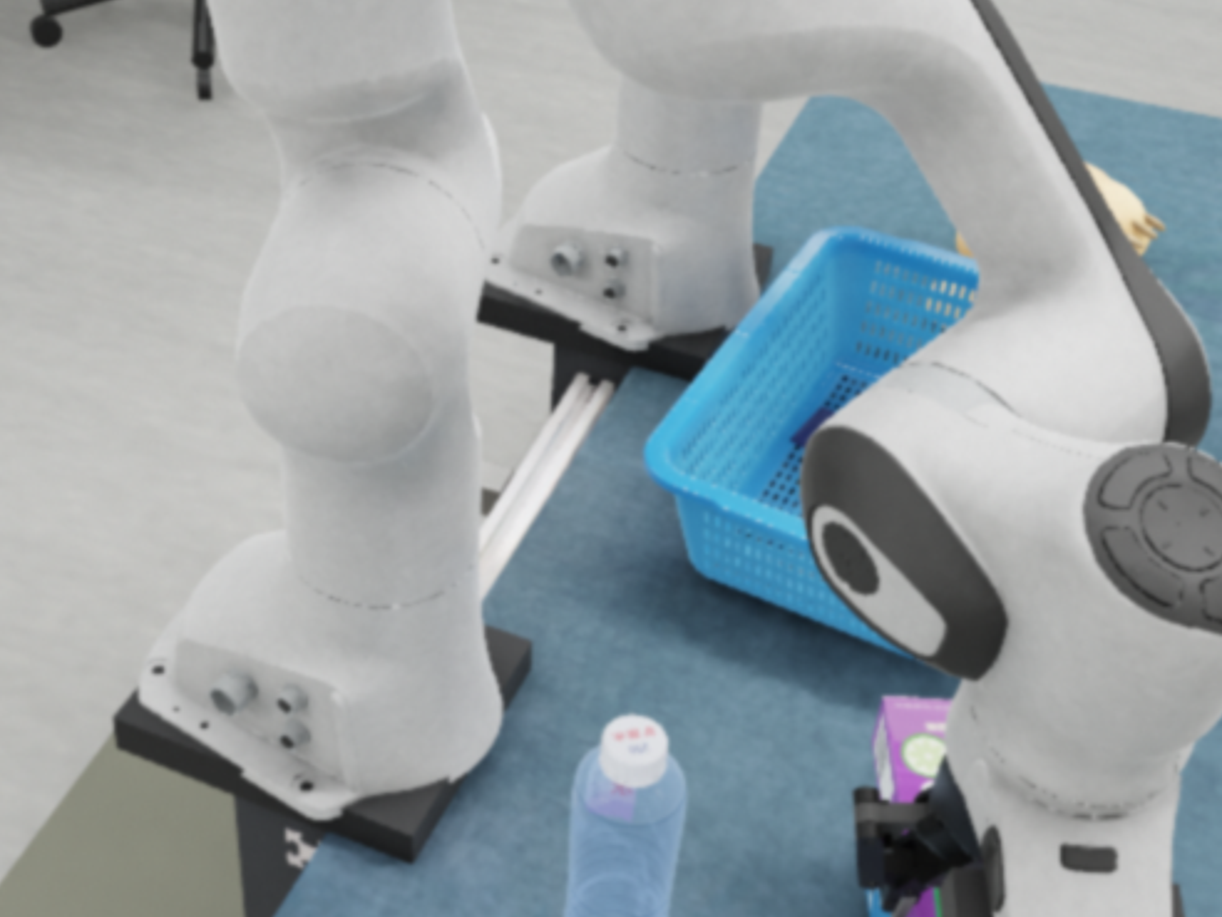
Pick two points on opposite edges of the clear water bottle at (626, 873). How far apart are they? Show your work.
Actual span ~ 5.3 cm
Opposite edges: (569, 869), (672, 877)
Span in the image = sqrt((672 - 569)**2 + (877 - 869)**2) = 103 px
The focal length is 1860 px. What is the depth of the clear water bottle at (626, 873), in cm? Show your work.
Distance = focal length * actual span / span in the image = 1860 * 5.3 / 103 = 95.7 cm
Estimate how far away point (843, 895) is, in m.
1.06
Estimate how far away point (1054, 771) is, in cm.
70.5
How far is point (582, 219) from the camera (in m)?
1.44
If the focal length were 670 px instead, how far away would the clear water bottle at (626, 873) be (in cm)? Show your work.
Distance = focal length * actual span / span in the image = 670 * 5.3 / 103 = 34.5 cm
